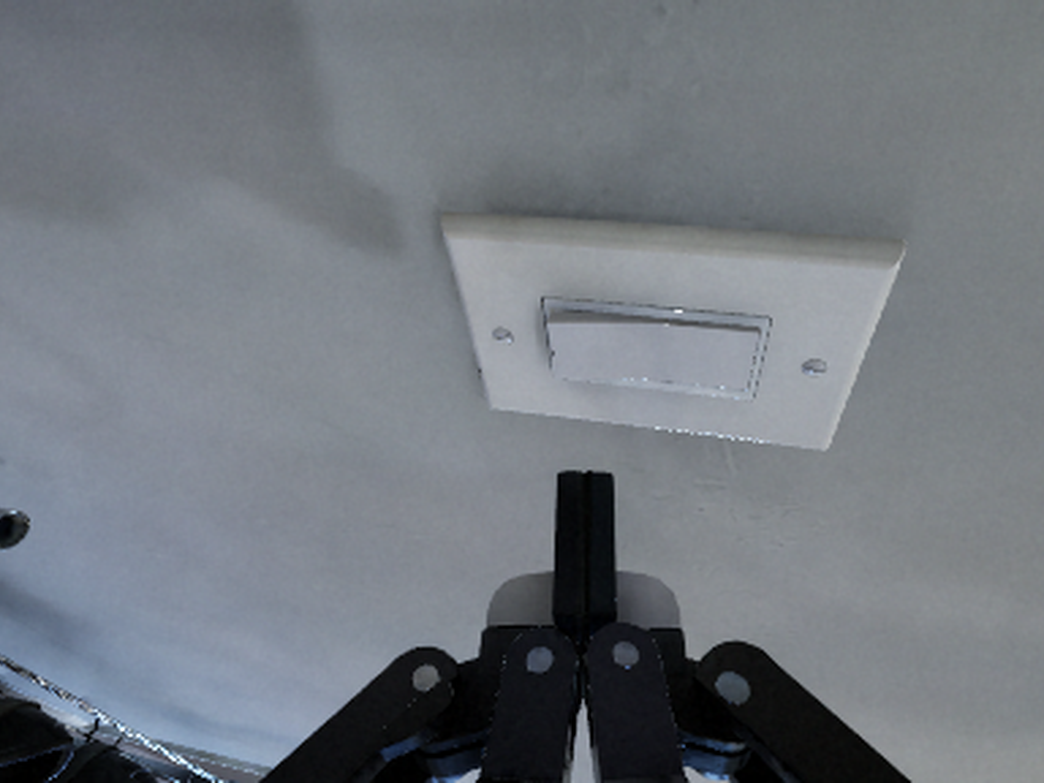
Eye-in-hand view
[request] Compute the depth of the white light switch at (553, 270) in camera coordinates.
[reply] 16.7 centimeters
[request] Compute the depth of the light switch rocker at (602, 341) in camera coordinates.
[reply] 17.8 centimeters
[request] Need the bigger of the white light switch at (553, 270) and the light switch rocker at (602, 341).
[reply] The white light switch
